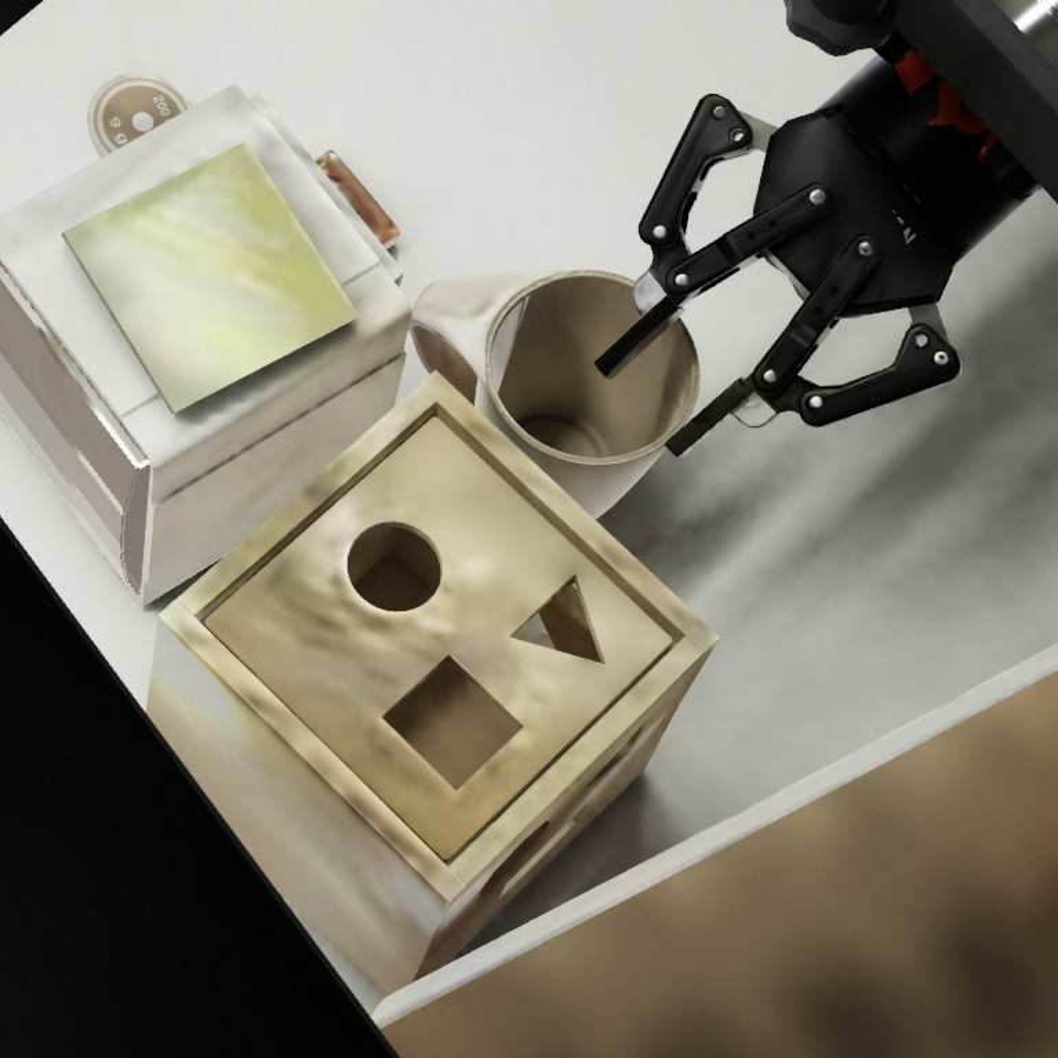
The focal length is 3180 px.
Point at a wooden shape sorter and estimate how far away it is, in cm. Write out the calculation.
Location: (436, 475)
Endpoints: (321, 517), (560, 753)
Size in pixels = √((560 - 321)² + (753 - 517)²) = 336 px
Real size ≈ 11.8 cm
Distance from the camera = focal length × real size / size in pixels = 3180 × 11.8 / 336 = 111.7 cm
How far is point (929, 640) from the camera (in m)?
1.278
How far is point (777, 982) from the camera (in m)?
1.069
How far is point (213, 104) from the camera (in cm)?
117.5
